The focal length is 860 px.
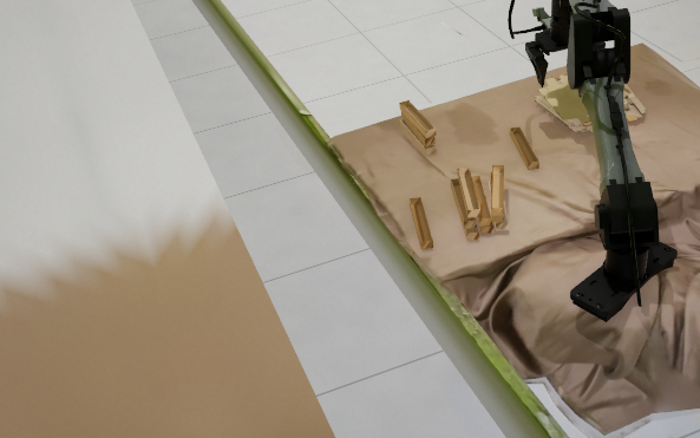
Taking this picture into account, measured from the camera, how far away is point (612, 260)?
4.408ft

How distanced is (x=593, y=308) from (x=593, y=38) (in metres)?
0.452

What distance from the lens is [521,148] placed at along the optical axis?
171.6 cm

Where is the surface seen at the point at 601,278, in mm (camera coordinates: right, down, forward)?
(401, 94, 1371)

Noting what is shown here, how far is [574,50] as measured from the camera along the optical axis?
139.7 cm

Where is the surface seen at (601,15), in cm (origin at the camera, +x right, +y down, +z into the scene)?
(40.9, -33.0, 140.0)

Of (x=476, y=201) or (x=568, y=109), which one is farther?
(x=568, y=109)

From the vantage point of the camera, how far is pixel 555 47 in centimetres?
164.8

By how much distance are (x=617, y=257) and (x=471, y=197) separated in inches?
12.04

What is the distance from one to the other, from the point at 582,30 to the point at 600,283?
40.8 centimetres

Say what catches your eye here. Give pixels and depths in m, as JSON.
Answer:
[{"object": "folded tray", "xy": [468, 193], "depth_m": 1.557}]

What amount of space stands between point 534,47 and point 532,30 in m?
0.062

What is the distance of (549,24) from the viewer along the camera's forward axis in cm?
169.4

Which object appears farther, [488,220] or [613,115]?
[488,220]

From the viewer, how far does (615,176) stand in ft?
4.357

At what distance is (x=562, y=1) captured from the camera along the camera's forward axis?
5.177ft

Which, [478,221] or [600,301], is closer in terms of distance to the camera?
[600,301]

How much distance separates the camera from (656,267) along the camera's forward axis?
1.378 metres
